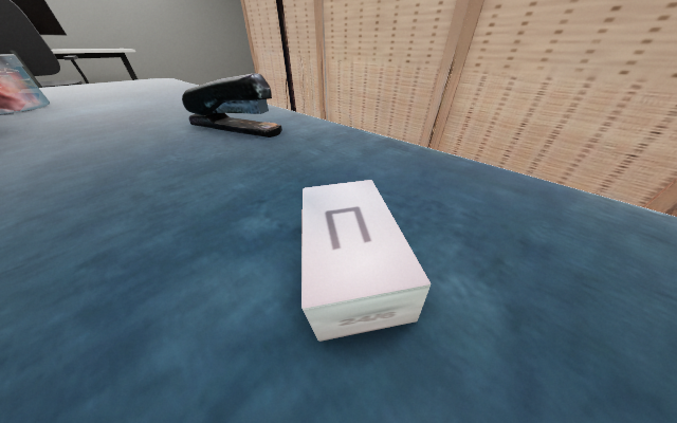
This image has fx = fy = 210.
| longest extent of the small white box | 6.0 cm |
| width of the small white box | 3.5 cm |
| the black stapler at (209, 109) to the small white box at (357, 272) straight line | 26.7 cm |
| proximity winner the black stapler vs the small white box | The small white box |
